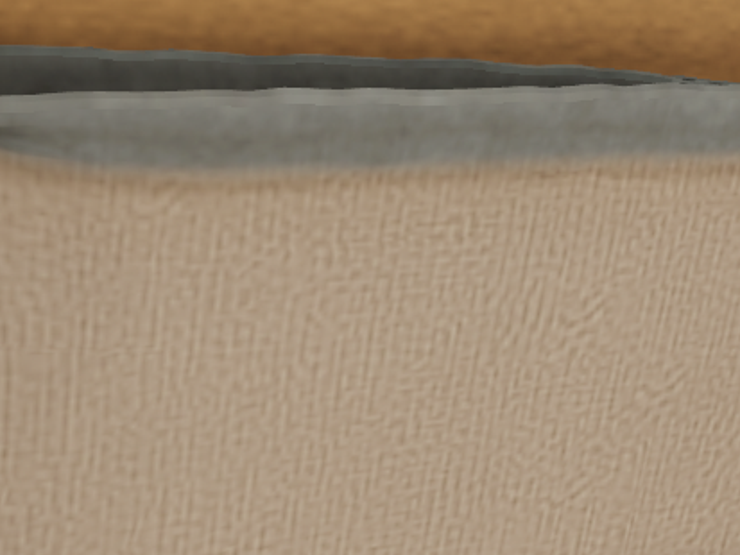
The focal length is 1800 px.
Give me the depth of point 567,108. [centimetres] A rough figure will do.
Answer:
25
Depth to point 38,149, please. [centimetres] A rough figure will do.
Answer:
22
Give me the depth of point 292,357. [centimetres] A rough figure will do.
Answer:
25
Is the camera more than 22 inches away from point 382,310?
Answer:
nope
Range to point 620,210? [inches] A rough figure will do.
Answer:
10
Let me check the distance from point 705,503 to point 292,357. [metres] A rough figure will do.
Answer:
0.08
